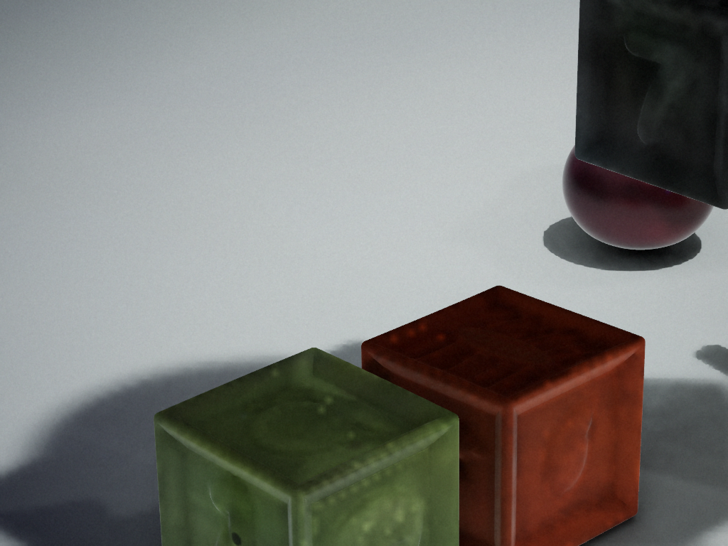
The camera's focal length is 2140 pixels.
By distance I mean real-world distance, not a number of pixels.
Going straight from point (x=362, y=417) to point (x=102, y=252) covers 25.5 cm.
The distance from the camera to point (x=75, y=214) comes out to 79.4 cm.
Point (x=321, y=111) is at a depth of 89.5 cm.
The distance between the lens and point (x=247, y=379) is 54.1 cm.
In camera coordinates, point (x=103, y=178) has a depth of 82.8 cm.
